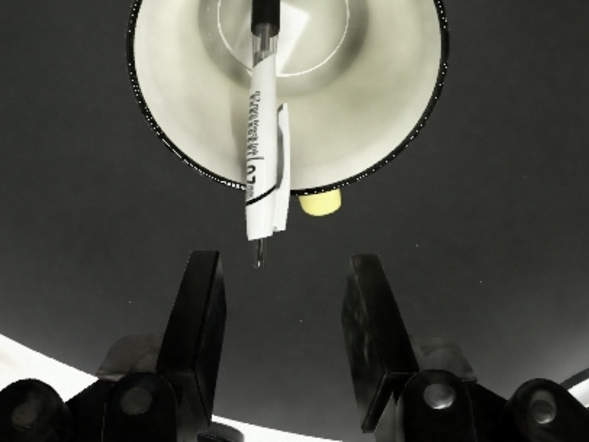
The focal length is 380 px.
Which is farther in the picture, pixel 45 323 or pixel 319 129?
pixel 45 323

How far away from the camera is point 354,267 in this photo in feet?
0.283

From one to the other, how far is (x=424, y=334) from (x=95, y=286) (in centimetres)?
31.3

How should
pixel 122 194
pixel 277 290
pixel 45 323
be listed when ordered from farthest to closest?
pixel 45 323 > pixel 277 290 > pixel 122 194

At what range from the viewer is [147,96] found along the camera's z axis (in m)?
0.106

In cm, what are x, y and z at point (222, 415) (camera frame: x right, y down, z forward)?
(-9.8, 27.4, 48.0)

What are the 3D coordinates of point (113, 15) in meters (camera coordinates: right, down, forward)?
(-0.091, -0.105, 0.158)

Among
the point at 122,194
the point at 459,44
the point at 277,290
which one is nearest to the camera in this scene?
the point at 459,44

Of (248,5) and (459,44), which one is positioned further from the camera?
(459,44)

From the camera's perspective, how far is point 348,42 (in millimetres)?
169

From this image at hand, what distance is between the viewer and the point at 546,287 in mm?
323

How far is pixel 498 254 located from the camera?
0.936ft

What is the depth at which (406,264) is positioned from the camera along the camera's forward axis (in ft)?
0.939

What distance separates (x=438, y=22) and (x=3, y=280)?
0.391 m

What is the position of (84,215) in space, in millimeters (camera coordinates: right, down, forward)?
(-148, -4, 241)

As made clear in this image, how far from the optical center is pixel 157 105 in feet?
0.364

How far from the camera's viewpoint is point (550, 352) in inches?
16.83

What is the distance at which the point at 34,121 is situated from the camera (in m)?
0.191

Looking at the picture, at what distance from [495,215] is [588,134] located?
9.6 centimetres

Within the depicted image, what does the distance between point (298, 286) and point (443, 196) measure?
13.0 cm

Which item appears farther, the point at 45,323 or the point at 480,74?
the point at 45,323

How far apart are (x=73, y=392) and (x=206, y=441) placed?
9.79 inches

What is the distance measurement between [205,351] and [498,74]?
0.693 ft
